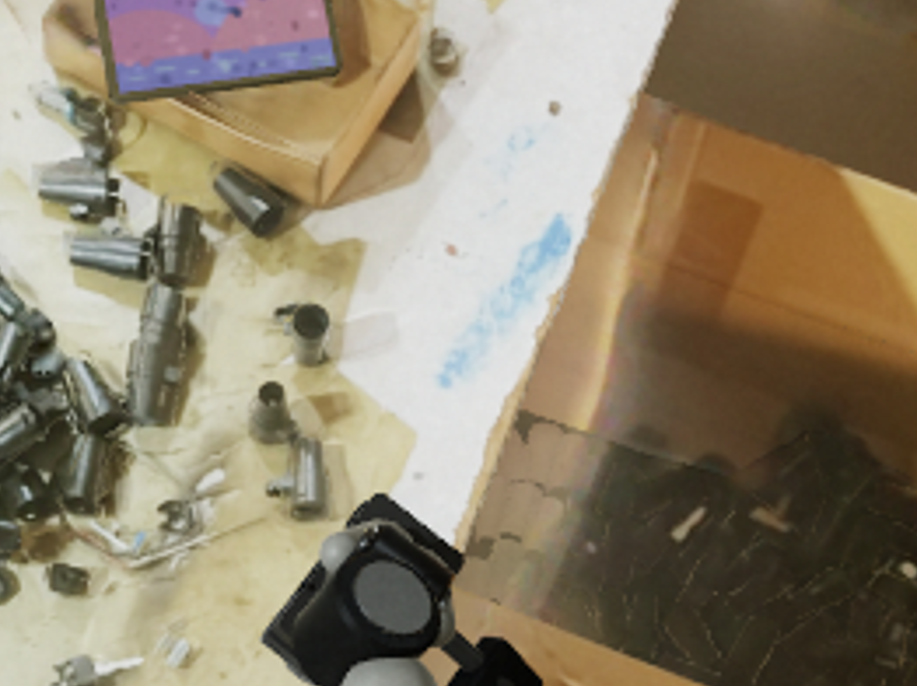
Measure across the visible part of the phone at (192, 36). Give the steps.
Real size ≈ 14.2 cm
Opposite edges: (102, 48), (335, 19)
Size in the image = sqrt((335 - 102)^2 + (48 - 19)^2) = 235 px
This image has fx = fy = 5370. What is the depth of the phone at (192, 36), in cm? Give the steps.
Distance = focal length * real size / size in the image = 5370 * 14.2 / 235 = 324.5 cm
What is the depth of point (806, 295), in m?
3.56
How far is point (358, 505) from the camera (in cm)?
306.1
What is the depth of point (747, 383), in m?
3.68
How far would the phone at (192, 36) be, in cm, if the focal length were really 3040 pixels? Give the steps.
Distance = focal length * real size / size in the image = 3040 * 14.2 / 235 = 183.7 cm
